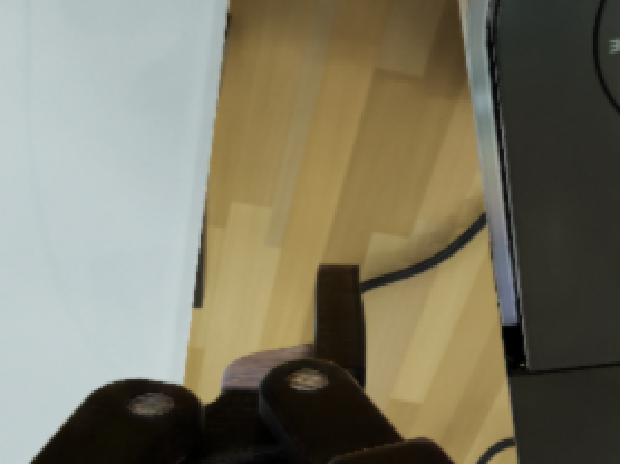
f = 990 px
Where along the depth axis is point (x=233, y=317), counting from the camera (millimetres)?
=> About 724mm.
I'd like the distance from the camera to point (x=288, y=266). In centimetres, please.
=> That's 68.7cm.
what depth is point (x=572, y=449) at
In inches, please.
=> That's 11.9in.
